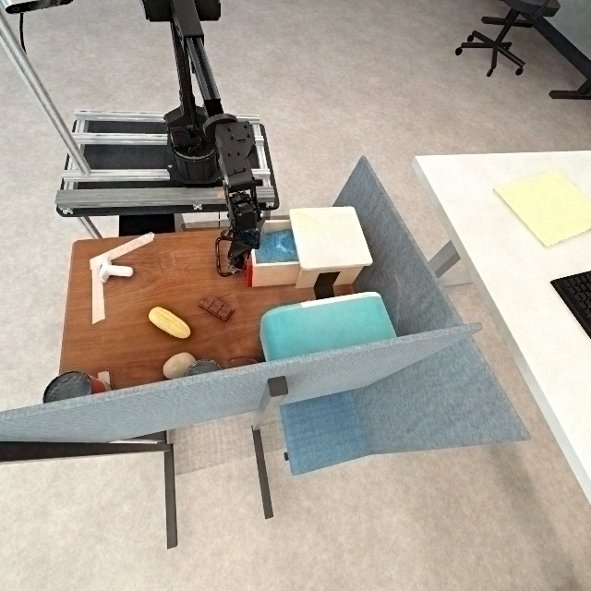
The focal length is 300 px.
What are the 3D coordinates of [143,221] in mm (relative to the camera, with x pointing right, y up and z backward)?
(-468, 229, -922)

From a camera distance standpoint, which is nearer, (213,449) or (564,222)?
(564,222)

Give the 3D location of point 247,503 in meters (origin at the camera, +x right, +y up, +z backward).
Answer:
(-0.167, -0.718, -1.033)

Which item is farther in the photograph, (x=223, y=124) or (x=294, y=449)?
(x=294, y=449)

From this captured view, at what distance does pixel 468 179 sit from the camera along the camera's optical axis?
0.851m

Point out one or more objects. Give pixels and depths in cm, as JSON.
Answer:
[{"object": "white drawer cabinet", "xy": [329, 228], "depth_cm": 63.0}, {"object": "pale yellow ribbed vegetable", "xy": [171, 327], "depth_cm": 55.9}, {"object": "brown chocolate bar", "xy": [225, 310], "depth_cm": 61.1}, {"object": "red fronted drawer", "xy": [266, 272], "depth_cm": 61.1}]

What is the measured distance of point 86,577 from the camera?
895mm

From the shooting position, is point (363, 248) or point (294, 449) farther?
point (294, 449)

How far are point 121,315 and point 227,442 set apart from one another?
0.730m

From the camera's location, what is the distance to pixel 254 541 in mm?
990

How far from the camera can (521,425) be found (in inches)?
18.11

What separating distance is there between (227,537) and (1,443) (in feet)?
3.023

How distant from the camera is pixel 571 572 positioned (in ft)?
3.557

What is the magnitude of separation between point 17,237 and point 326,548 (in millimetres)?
1783

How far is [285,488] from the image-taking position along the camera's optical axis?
1069mm

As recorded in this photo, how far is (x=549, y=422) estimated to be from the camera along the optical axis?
0.587 metres

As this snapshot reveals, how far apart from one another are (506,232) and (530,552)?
3.897 ft

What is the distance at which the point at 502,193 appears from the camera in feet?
2.740
